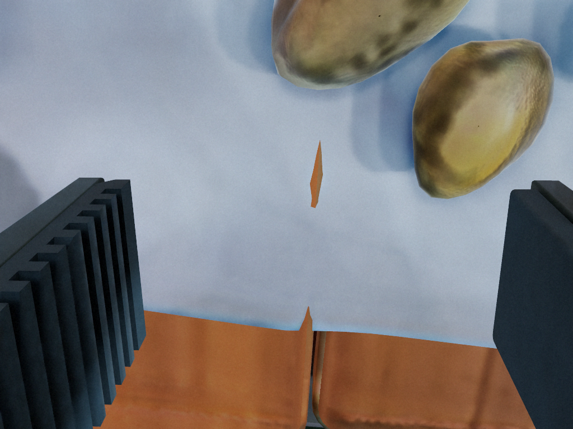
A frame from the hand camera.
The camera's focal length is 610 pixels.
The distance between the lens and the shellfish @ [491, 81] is 6.4 inches.
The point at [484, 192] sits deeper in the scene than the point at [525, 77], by 1.5 inches.
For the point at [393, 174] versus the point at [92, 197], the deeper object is the point at [393, 174].
